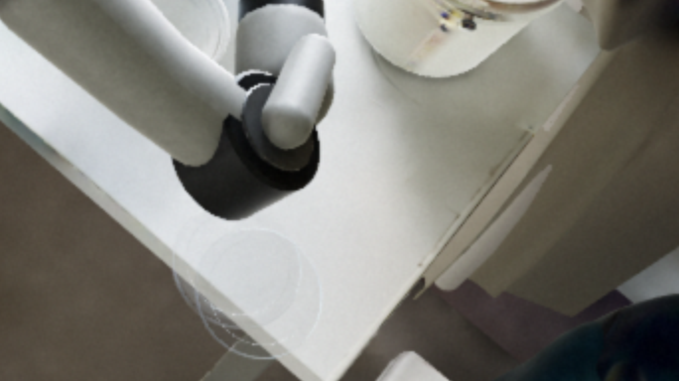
[INFO] farther of the spot at pixel (568,86) and the spot at pixel (304,104): the spot at pixel (568,86)
[INFO] the white lidded bucket located at (423,42) observed depth: 1.66 m
[INFO] the spot at pixel (290,22) z distance from camera: 1.19 m
[INFO] the spot at pixel (334,205) z-depth: 1.65 m
[INFO] the clear plastic lid located at (272,278) z-depth: 1.59 m
[INFO] the spot at pixel (20,118) camera range: 1.58 m
[INFO] depth to the spot at pixel (294,131): 1.11 m
[INFO] distance from camera to the spot at pixel (102,137): 1.60 m
